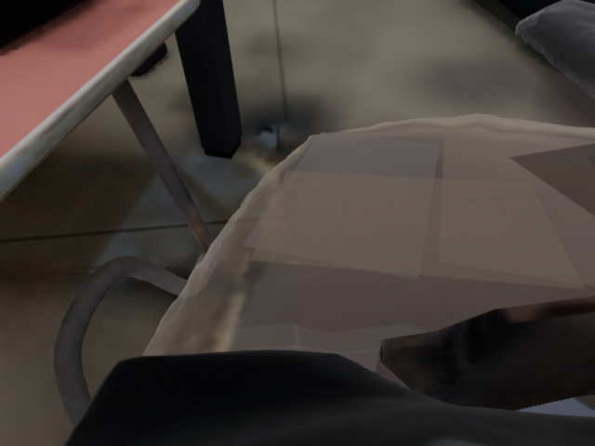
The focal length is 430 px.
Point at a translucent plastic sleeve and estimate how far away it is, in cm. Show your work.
Pixel: (405, 233)
Edges: (269, 211), (557, 236)
Size in the image = √((557 − 269)² + (236 − 211)²) = 289 px
Real size ≈ 21.4 cm
Depth = focal length × real size / size in the image = 430 × 21.4 / 289 = 31.8 cm
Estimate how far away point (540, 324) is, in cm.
14.2
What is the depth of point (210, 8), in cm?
44.2
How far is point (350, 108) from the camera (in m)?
0.650
